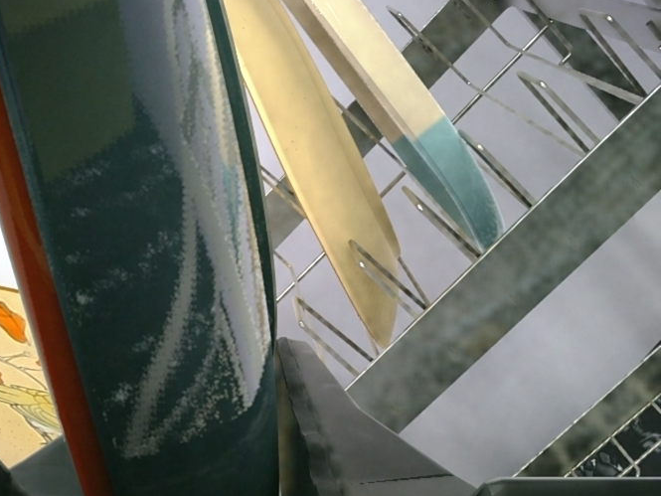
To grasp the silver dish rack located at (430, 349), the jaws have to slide right.
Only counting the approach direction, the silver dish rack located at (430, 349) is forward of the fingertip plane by 0.102 m.
